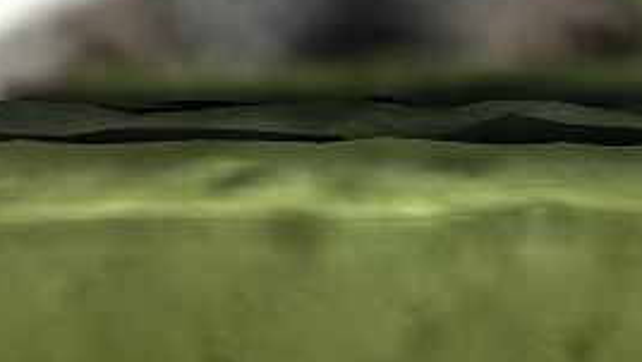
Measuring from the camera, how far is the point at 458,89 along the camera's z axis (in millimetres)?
75

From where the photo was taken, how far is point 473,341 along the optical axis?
2.43 inches

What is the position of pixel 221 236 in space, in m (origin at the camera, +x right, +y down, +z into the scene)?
(-0.007, 0.004, 0.059)

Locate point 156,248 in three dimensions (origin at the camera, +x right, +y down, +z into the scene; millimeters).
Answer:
(-11, 5, 60)

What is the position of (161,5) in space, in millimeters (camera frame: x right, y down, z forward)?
(-13, -15, 73)

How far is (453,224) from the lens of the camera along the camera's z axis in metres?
0.06

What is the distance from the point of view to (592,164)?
0.06 metres

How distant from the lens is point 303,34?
0.07m

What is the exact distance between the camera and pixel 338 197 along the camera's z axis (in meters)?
0.06

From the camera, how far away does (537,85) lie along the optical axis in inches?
2.93

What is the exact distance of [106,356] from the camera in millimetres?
63

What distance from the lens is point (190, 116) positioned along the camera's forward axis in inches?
2.90
